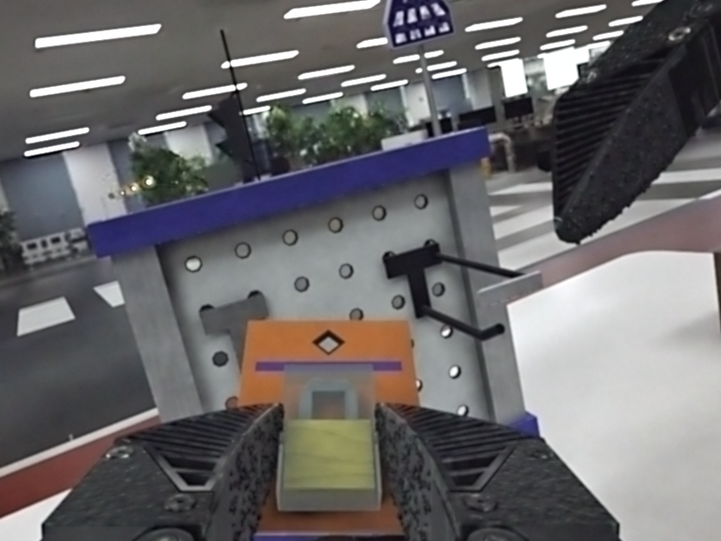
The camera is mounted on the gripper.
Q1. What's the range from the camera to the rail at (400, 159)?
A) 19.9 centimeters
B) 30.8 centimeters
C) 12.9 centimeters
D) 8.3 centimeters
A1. B

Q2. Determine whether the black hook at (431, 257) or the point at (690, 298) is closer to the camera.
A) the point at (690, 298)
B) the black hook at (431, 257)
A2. B

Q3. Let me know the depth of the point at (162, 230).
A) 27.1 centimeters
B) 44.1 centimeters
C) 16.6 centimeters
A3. A

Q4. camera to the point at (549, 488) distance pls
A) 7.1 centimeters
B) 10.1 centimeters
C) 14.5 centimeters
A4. B

